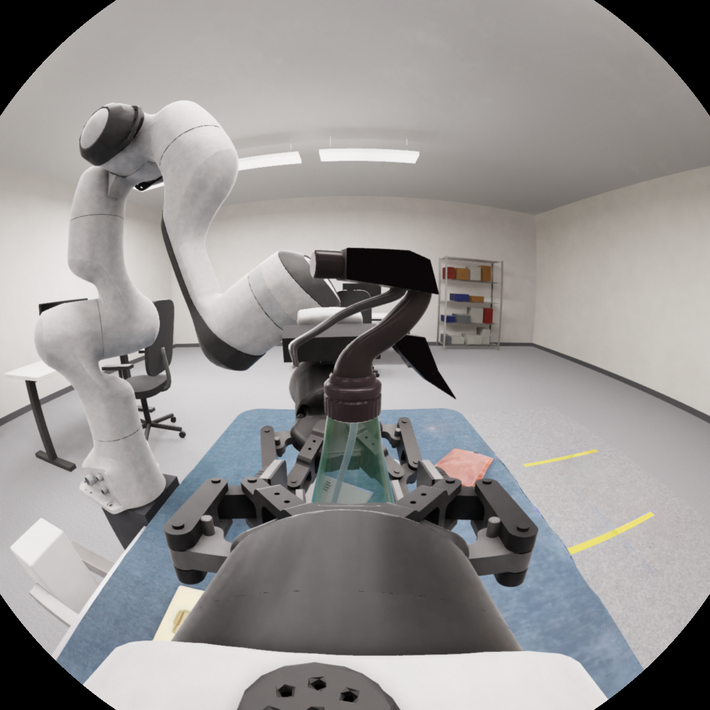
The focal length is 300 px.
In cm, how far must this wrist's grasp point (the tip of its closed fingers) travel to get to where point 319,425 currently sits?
6.9

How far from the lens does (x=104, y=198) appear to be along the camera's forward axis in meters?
0.307

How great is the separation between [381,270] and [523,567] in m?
0.148

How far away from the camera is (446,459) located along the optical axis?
606 mm

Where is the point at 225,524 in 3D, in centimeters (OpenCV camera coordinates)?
(-6.4, 8.3, 11.9)

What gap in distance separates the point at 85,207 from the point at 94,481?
50.1 centimetres

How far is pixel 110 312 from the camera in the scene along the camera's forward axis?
0.368 metres

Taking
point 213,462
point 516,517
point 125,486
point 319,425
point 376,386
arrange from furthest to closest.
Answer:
1. point 213,462
2. point 125,486
3. point 319,425
4. point 376,386
5. point 516,517

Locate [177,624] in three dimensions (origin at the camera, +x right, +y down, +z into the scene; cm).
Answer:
(-20.4, 31.1, 19.3)

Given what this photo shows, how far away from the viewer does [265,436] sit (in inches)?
9.38

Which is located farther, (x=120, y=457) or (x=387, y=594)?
(x=120, y=457)

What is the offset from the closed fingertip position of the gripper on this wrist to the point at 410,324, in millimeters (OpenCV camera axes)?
(33, -95, -23)

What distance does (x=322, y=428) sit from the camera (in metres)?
0.242

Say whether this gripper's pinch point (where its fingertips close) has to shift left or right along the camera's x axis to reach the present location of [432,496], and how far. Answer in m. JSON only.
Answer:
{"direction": "right", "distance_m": 0.034}

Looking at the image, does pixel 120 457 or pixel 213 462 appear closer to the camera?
pixel 120 457

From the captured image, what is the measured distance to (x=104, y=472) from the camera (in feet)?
1.225

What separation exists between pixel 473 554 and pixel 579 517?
177.9cm

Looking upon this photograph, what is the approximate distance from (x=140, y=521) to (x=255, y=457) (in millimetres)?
308

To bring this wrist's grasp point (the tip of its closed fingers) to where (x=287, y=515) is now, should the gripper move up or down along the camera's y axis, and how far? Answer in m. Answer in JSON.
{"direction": "up", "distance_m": 0.021}

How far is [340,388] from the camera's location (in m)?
0.151

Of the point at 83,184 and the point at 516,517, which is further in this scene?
the point at 83,184

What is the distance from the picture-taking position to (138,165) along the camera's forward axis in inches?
12.14

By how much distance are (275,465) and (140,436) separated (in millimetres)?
460

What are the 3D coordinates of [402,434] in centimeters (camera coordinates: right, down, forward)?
(4.2, 7.0, 25.2)

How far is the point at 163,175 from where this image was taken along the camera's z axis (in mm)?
286

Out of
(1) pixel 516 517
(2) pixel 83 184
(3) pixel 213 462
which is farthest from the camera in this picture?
(3) pixel 213 462

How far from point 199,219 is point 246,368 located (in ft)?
0.690
